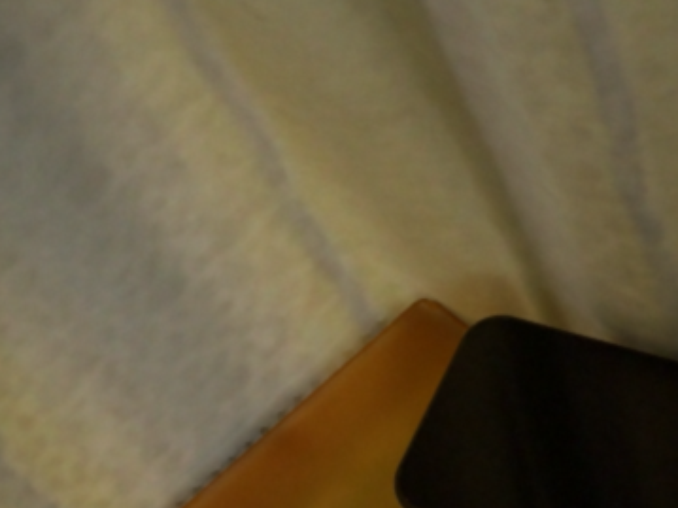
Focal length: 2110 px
Could you estimate how far the spot at pixel column 643, row 461 is from the camera? In m, please. Leave out the unit.
0.678
Could you estimate how far the spot at pixel column 416, row 439 is from the camera? In m, please. Leave out the unit.
0.705
Could you estimate how far the phone at column 660, row 465 is from the camera? In m, please. Leave out the unit.
0.676
Could you estimate how far the spot at pixel column 476, row 372 is from the camera? In m, please. Leave out the unit.
0.713
Could you estimate how far the spot at pixel column 609, row 414 is from the camera? In m, please. Leave out the unit.
0.691
